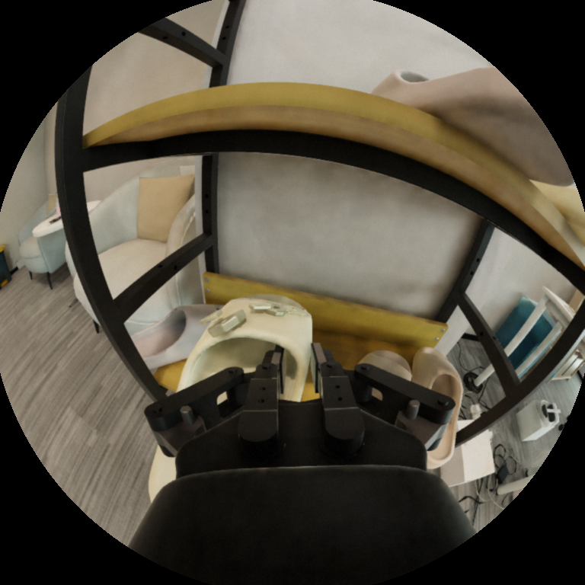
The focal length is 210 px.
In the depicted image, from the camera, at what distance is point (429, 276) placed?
1.272 ft

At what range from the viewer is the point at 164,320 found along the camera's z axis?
0.36m

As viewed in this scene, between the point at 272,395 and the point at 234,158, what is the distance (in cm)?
40.8

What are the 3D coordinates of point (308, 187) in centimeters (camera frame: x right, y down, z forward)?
(3.0, -19.0, 34.6)

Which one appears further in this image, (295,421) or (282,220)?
(282,220)

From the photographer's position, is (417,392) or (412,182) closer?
(417,392)

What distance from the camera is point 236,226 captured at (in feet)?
1.37

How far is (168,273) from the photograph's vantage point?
0.28 meters

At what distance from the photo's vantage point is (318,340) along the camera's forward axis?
0.43 meters

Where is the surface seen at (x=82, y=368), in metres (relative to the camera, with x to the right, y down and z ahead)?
(-1.043, 0.377, 0.611)

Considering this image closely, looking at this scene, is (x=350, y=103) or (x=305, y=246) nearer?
(x=350, y=103)

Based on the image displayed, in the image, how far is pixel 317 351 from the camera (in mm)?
134

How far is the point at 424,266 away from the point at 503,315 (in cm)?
150.1

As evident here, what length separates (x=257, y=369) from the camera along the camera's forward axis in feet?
0.36

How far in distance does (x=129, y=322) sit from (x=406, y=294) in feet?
2.70

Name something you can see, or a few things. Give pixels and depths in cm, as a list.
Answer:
- shoe rack [304,111]: 8.2 cm

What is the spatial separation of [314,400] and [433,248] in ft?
1.35

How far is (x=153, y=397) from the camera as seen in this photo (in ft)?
0.91
